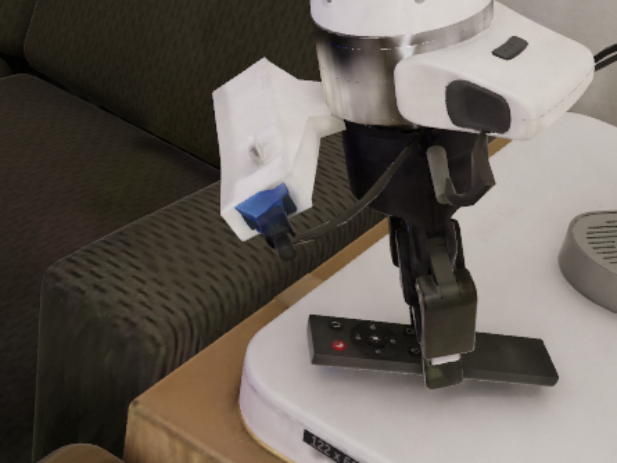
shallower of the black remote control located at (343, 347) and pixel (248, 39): the black remote control located at (343, 347)
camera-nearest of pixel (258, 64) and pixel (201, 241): pixel (258, 64)
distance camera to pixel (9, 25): 54.9in
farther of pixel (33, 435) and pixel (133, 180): pixel (133, 180)
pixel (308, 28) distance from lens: 45.4in
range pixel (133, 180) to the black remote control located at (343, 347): 26.8in
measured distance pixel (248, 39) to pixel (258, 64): 26.5in
